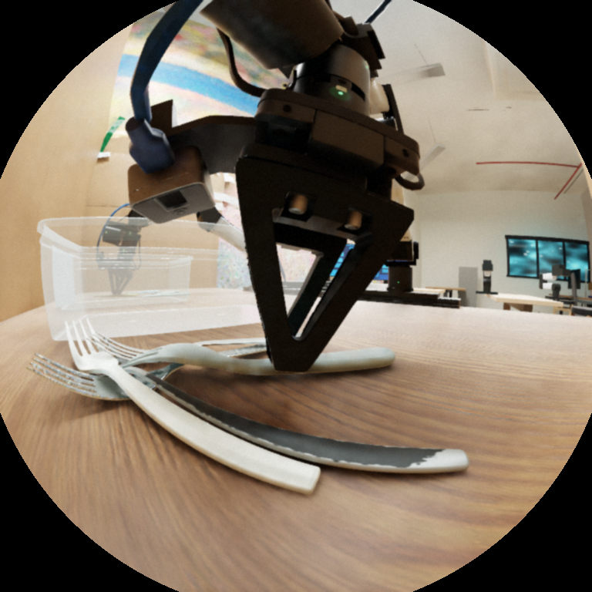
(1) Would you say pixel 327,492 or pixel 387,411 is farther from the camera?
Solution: Pixel 387,411
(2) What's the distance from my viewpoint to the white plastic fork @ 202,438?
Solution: 50mm
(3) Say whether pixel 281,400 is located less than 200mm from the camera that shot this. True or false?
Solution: True
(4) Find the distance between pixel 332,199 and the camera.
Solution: 67mm
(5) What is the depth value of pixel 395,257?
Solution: 462mm
